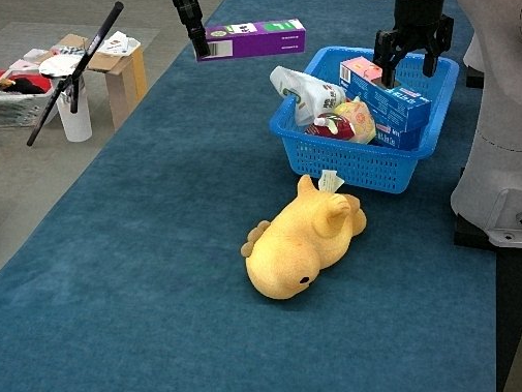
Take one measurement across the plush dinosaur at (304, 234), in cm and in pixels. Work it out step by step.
Actual size ≈ 17.5 cm
Opposite edges: (256, 287), (342, 194)
Apparent size = √((342 - 256)² + (287 - 194)²) = 127 px
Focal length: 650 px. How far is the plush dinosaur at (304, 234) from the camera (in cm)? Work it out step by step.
Distance from the camera = focal length · actual size / apparent size = 650 · 17.5 / 127 = 89.6 cm
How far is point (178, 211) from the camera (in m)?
1.10
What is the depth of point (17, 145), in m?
2.72
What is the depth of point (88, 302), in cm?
94.5
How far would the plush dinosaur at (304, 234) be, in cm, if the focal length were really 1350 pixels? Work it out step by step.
Distance from the camera = focal length · actual size / apparent size = 1350 · 17.5 / 127 = 186.0 cm
